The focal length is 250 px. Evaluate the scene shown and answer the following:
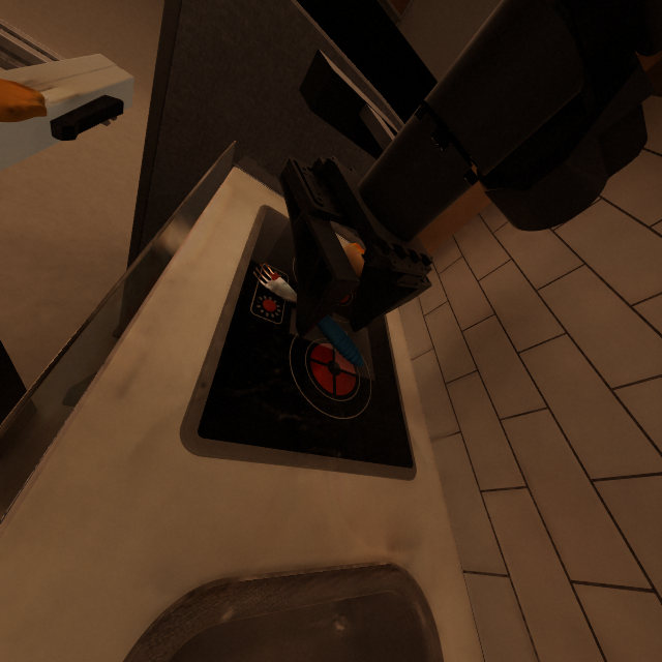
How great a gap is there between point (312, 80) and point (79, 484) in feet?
0.860

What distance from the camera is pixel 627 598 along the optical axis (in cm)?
13.6

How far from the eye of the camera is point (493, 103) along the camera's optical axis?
0.386ft

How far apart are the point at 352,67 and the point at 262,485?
1.714 ft

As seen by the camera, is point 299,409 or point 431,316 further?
point 431,316

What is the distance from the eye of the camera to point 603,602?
14.1cm

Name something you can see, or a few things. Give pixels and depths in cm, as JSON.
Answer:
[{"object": "blue handled fork", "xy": [355, 359], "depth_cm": 23.3}]

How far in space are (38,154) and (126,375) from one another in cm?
135.7

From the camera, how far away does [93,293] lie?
2.483 ft

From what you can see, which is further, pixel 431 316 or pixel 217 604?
pixel 431 316

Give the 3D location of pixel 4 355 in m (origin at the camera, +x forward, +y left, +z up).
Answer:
(0.380, 0.500, -0.037)

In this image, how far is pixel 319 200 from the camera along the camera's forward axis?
165 mm

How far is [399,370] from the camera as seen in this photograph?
29.5 centimetres

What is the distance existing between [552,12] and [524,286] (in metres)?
0.192

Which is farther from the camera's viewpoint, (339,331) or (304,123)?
(304,123)

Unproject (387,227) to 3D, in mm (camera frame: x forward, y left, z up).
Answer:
(165, -38, 69)

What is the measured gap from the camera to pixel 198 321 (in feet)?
0.575

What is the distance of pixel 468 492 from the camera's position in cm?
21.6
